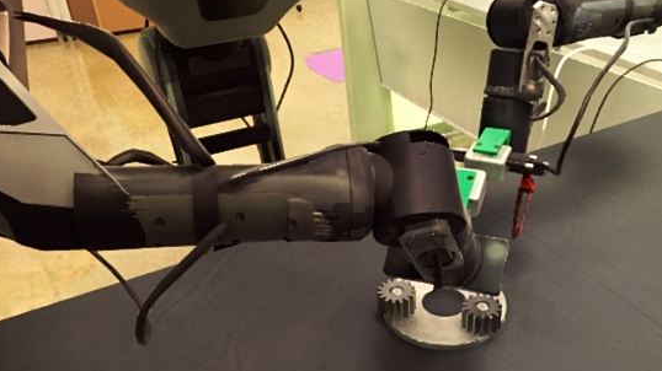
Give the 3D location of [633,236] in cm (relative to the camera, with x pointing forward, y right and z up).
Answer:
(76.7, 39.7, -6.6)

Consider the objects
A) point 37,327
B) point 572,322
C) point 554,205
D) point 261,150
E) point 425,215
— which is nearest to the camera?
point 425,215

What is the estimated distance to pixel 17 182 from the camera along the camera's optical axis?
35.6cm

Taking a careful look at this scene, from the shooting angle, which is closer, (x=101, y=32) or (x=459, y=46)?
(x=101, y=32)

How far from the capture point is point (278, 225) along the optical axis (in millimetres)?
383

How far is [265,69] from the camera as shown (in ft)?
3.505

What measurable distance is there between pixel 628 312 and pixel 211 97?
71.0 centimetres

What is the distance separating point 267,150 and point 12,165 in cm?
82.3

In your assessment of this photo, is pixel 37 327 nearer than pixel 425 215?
No

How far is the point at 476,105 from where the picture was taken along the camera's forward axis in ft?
7.177

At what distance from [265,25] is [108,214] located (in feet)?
2.113

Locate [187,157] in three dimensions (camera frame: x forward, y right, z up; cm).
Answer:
(105.1, -22.4, 4.2)

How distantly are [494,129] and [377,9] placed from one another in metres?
1.989

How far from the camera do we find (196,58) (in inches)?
39.74

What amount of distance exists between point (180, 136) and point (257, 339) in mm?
359

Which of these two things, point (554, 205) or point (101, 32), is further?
point (554, 205)

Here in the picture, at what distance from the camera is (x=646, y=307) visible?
64.6cm

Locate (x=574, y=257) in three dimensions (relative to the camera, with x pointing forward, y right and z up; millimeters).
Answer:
(739, 304, -90)

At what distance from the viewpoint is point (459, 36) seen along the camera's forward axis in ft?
6.949

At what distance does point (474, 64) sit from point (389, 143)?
181.0 cm

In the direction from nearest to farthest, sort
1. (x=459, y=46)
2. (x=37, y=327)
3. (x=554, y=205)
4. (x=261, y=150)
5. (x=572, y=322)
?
1. (x=572, y=322)
2. (x=37, y=327)
3. (x=554, y=205)
4. (x=261, y=150)
5. (x=459, y=46)

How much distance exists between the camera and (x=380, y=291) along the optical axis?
66.1 centimetres

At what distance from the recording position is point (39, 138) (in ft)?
1.192
